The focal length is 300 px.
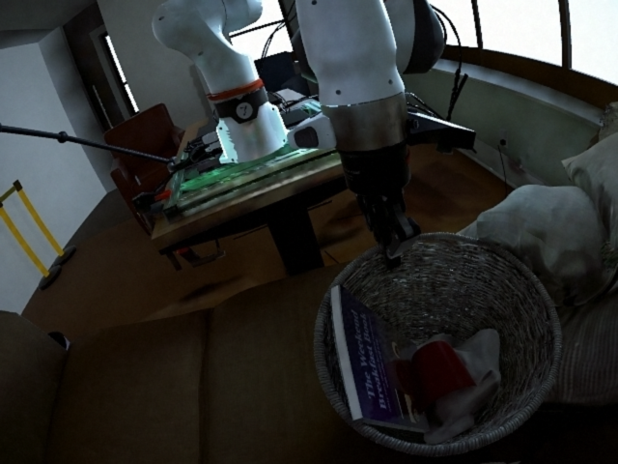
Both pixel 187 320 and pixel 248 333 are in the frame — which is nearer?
pixel 248 333

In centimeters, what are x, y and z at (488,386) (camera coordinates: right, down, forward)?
(21.9, 18.9, 29.2)

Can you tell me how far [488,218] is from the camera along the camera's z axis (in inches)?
12.99

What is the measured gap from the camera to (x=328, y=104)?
265mm

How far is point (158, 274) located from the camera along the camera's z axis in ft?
5.851

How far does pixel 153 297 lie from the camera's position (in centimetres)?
161.0

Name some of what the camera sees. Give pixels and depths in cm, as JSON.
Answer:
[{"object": "grey wicker basket", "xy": [502, 410], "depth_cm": 25.5}, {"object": "blue book", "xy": [362, 354], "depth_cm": 29.2}]

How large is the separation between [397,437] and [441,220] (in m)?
1.282

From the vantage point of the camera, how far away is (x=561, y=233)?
0.984 feet

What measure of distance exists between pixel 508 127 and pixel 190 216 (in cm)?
169.9

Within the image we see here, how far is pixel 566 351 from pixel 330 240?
135.9cm

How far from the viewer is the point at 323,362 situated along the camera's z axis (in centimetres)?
27.9

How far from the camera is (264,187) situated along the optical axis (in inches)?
25.42

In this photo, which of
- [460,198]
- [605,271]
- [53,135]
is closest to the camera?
[605,271]

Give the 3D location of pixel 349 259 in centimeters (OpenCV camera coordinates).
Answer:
(19.5, 13.4, 145.9)

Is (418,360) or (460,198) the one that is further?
(460,198)

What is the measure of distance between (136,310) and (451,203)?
76.03 inches

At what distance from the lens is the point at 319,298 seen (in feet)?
2.192
